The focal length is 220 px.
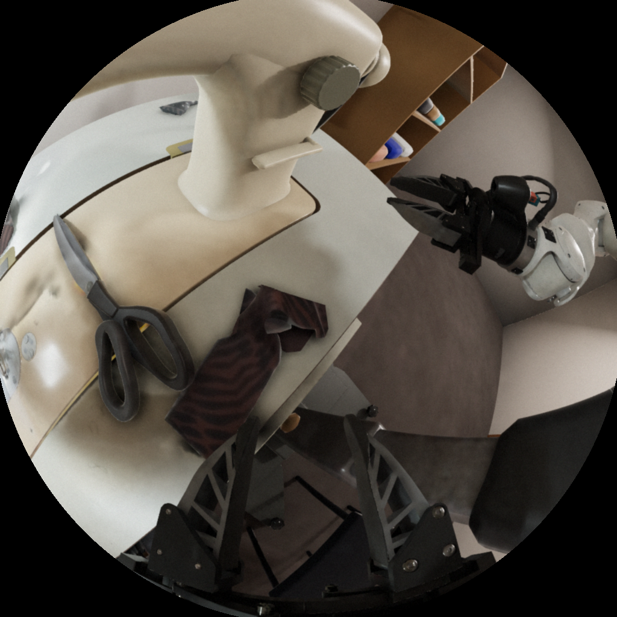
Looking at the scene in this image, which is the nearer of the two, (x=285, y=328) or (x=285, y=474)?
(x=285, y=328)

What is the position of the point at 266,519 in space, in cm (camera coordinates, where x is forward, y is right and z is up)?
(60.6, -17.8, -89.6)

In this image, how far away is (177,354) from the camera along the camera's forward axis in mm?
118

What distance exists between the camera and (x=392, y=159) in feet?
3.75

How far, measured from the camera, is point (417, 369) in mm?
1298

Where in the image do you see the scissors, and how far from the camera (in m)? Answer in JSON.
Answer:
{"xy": [109, 331], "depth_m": 0.104}

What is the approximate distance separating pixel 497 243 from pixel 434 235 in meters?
0.08

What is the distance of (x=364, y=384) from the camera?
3.550 ft

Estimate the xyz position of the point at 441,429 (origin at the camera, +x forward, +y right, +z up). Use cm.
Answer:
(124.7, 99.7, -90.6)

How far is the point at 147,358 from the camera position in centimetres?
11.6

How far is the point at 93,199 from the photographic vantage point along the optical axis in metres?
0.13

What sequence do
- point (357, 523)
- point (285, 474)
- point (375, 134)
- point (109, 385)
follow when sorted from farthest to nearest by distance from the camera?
point (285, 474)
point (375, 134)
point (357, 523)
point (109, 385)

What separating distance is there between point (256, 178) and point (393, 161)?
140.5cm

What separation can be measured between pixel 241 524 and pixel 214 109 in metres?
0.25

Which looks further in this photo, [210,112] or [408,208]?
[408,208]

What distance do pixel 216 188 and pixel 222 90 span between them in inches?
3.93

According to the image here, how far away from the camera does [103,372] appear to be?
0.327 ft

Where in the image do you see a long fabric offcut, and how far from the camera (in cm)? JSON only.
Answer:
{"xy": [202, 423], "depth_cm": 13.2}

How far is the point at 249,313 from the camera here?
0.17 metres
